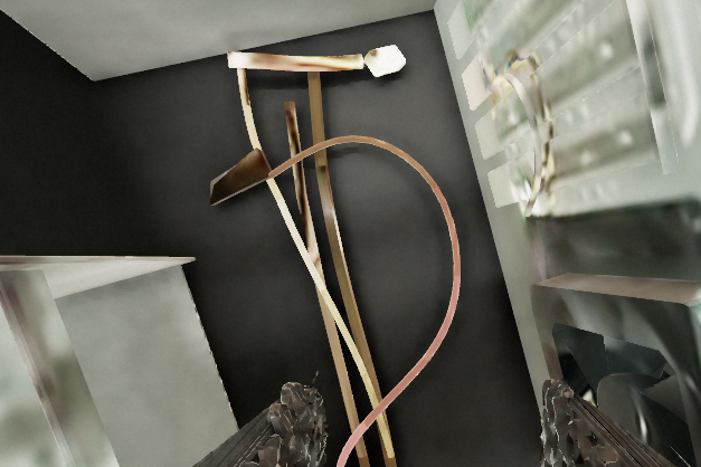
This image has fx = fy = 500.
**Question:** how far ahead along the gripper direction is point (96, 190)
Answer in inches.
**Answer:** 4.9 inches

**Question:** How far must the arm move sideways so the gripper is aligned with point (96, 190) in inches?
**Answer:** left 5.1 inches

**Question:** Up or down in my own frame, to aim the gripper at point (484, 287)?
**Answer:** down

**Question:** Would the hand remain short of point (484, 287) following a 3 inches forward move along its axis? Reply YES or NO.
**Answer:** YES

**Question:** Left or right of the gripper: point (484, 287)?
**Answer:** right

